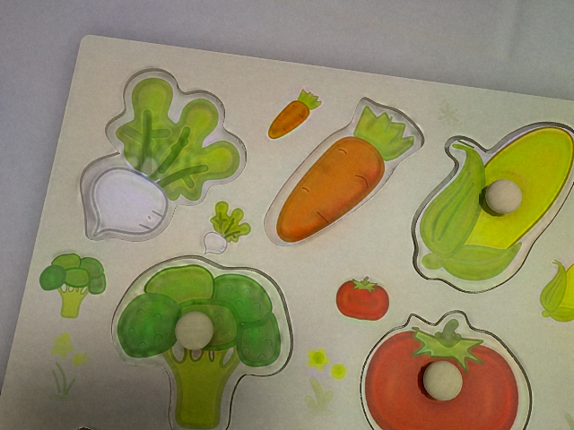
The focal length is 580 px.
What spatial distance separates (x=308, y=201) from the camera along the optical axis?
227 millimetres

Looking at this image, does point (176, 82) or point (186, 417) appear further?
point (176, 82)

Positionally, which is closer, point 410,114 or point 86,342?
point 86,342

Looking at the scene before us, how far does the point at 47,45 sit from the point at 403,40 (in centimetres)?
15.0

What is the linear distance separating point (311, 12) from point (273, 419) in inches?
6.56

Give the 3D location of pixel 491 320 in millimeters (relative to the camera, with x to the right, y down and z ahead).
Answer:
(76, 39, 216)

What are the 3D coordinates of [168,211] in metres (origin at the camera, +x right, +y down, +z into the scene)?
(-0.046, -0.001, 0.225)

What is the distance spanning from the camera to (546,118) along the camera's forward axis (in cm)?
23.4

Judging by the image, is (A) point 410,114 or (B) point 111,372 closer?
(B) point 111,372

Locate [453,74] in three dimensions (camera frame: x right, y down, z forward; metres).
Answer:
(0.070, -0.059, 0.243)

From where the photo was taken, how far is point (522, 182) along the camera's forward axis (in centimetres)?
22.8

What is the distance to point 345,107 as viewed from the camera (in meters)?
0.233

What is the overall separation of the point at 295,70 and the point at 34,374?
0.502ft

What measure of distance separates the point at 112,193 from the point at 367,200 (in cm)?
10.0

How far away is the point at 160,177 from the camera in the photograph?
22.8cm

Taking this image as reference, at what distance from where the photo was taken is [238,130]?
0.230m

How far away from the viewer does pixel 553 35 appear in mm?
248

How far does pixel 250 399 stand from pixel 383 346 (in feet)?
0.171

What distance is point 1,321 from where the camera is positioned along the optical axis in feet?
0.714

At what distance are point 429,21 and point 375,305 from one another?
0.124 meters

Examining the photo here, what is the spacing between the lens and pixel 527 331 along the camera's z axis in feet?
0.706
